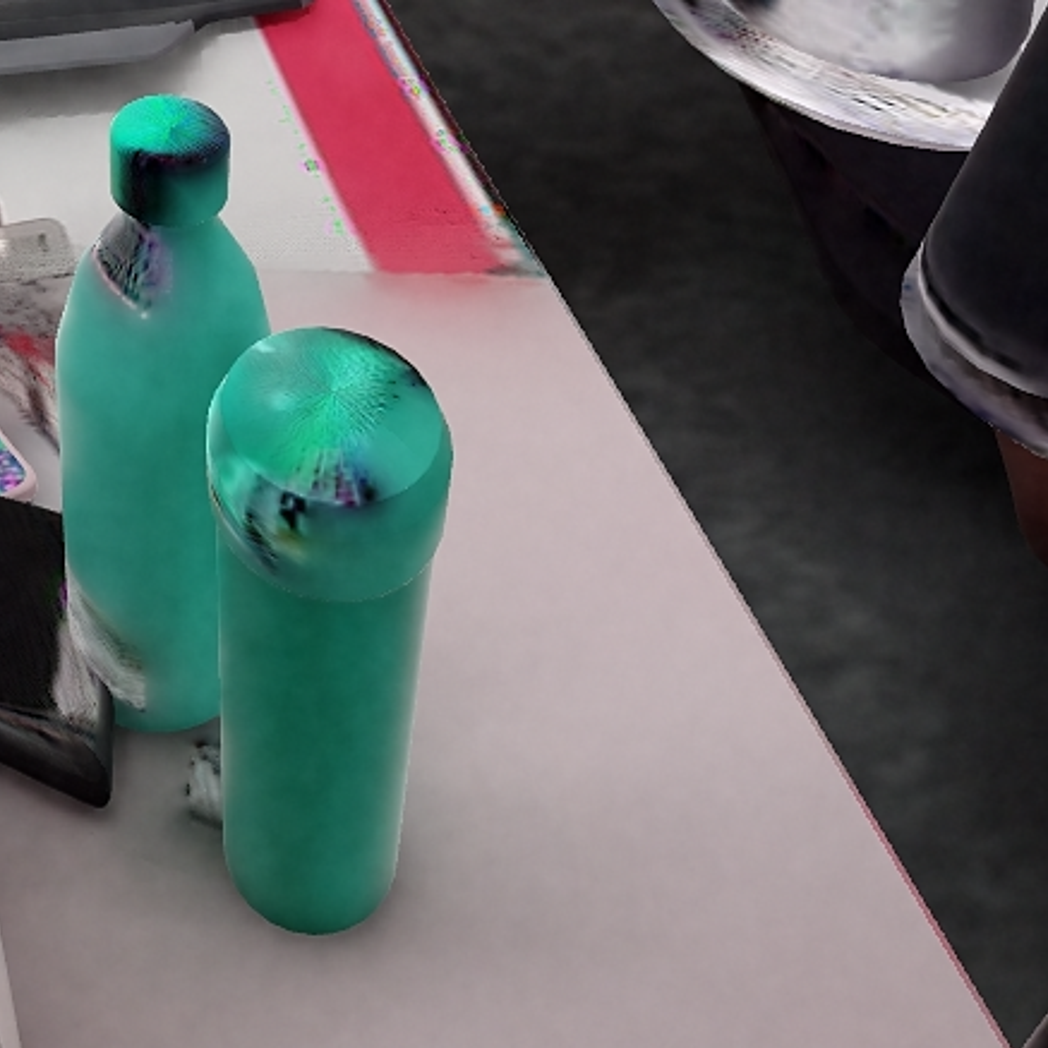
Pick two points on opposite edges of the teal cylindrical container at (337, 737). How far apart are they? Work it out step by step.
Physical size: about 5.8 cm
Edge pixels: (220, 723), (409, 746)
Apparent size = sqrt((409 - 220)^2 + (746 - 723)^2) = 190 px
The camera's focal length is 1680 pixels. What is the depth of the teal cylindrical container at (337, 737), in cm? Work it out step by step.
Distance = focal length * physical size / apparent size = 1680 * 5.8 / 190 = 51.3 cm
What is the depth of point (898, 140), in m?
0.329
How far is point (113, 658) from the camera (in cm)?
58.3
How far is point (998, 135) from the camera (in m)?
0.271
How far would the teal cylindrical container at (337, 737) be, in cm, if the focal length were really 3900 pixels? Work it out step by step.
Distance = focal length * physical size / apparent size = 3900 * 5.8 / 190 = 119.1 cm
